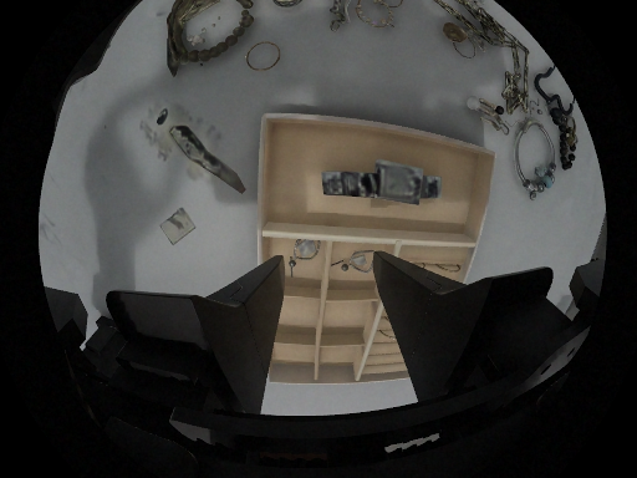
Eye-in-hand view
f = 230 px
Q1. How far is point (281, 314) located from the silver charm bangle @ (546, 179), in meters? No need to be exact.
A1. Just about 0.27 m.

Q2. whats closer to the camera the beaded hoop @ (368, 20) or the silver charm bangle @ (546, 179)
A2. That's the beaded hoop.

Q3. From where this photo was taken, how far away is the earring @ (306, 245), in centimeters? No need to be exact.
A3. Depth: 16 cm.

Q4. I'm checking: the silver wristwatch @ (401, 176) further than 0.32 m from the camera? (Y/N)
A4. N.

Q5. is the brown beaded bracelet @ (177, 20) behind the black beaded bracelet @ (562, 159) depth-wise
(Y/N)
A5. N.

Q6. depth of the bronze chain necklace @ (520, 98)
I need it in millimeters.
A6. Depth: 116 mm.

